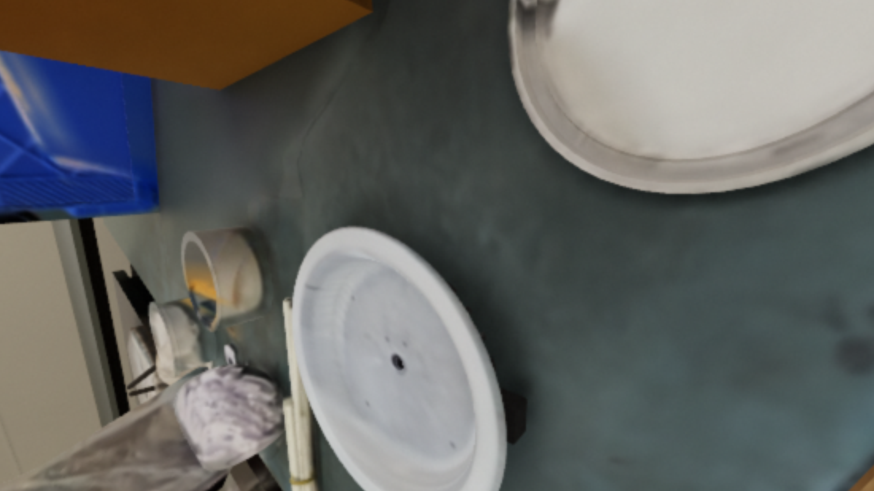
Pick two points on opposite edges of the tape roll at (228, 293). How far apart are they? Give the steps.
Physical span ≈ 8.5 cm
Edges: (216, 229), (239, 323)
Span in the image = sqrt((239 - 216)^2 + (323 - 229)^2) = 97 px
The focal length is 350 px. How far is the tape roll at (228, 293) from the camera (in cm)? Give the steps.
Distance from the camera = focal length * physical span / span in the image = 350 * 8.5 / 97 = 30.7 cm
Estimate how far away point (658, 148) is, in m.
0.108
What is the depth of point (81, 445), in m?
0.299
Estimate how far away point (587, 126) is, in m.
0.119
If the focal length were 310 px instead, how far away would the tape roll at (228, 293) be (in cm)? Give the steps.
Distance from the camera = focal length * physical span / span in the image = 310 * 8.5 / 97 = 27.2 cm
